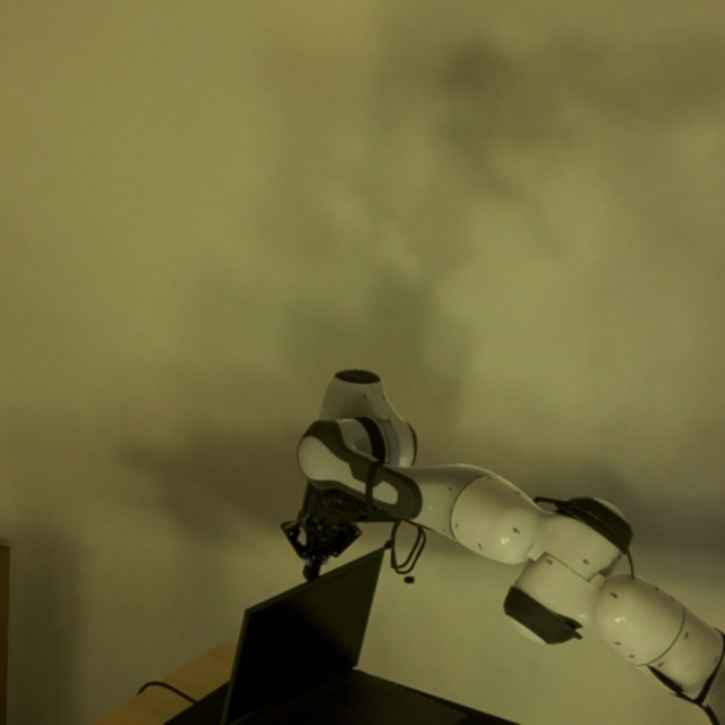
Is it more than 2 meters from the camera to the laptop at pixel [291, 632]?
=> yes
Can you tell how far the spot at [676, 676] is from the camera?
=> 4.02 meters
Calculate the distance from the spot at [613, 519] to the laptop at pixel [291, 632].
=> 0.69 meters
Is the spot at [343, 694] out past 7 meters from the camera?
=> no
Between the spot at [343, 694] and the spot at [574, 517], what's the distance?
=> 0.75 meters
